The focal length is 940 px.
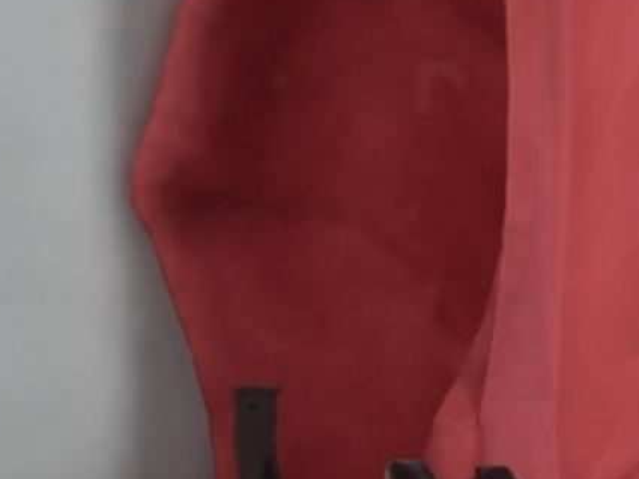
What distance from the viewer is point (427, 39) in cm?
26.6

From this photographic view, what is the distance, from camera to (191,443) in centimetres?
23.6

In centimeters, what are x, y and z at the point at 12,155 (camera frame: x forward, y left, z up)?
(20.4, 6.6, 1.8)

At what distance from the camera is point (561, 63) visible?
0.22 meters

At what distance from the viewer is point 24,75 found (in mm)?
204

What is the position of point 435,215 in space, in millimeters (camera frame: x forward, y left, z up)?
(273, -33, 7)

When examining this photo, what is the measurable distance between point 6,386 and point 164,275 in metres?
0.04

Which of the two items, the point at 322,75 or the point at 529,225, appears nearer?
the point at 529,225

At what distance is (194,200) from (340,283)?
0.05 meters

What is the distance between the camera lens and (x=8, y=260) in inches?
8.07

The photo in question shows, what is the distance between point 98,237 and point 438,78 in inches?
4.31

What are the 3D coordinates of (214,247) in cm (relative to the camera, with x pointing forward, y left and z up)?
(23.0, 2.6, -0.2)

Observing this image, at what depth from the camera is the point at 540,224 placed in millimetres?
186

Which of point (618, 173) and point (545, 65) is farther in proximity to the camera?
point (618, 173)

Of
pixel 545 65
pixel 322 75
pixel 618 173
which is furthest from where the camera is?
pixel 618 173

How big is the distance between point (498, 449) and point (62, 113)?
0.389 feet

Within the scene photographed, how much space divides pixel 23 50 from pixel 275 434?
114mm

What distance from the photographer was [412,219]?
268 mm

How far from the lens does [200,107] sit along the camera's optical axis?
0.22 metres

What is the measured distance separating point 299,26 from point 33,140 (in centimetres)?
7.4

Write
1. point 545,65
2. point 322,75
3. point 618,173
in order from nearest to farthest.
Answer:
point 545,65, point 322,75, point 618,173

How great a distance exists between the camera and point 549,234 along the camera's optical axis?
0.680ft

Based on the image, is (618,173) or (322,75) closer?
(322,75)
